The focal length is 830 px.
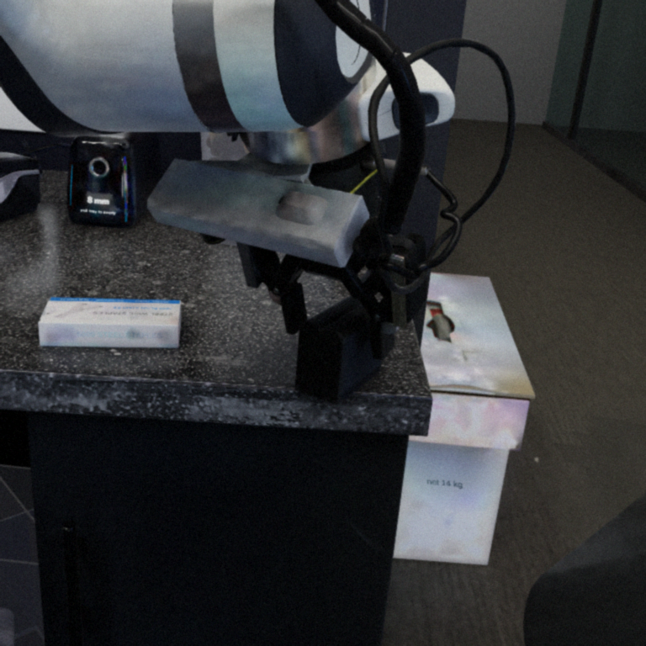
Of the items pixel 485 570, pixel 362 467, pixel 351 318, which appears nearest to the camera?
pixel 351 318

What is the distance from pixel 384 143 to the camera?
3.876 feet

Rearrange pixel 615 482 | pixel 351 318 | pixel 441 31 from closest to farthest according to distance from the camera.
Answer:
pixel 351 318 < pixel 441 31 < pixel 615 482

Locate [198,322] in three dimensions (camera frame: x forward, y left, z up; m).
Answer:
(0.741, 0.112, 0.000)

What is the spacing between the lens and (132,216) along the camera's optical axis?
0.964m

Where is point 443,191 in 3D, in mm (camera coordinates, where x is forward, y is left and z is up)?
(493, -72, 78)

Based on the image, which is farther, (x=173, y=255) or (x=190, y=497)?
(x=173, y=255)

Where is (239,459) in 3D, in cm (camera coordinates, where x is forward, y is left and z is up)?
(68.3, 6.9, -11.3)

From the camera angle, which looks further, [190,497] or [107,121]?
[190,497]

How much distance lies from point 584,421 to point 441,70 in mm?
1535

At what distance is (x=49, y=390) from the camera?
641 millimetres

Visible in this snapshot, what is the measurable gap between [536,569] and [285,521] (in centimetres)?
124.3

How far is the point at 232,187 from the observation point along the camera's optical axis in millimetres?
479

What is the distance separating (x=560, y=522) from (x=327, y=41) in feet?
5.844

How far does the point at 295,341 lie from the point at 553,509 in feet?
4.816

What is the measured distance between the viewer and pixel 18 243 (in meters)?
0.898

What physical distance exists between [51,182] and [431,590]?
43.62 inches

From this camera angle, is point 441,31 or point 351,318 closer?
point 351,318

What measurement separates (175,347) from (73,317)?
0.086 meters

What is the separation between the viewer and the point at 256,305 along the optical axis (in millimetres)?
786

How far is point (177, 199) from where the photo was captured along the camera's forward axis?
19.18 inches

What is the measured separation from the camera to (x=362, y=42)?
0.330m

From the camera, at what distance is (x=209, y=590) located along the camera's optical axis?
738 mm
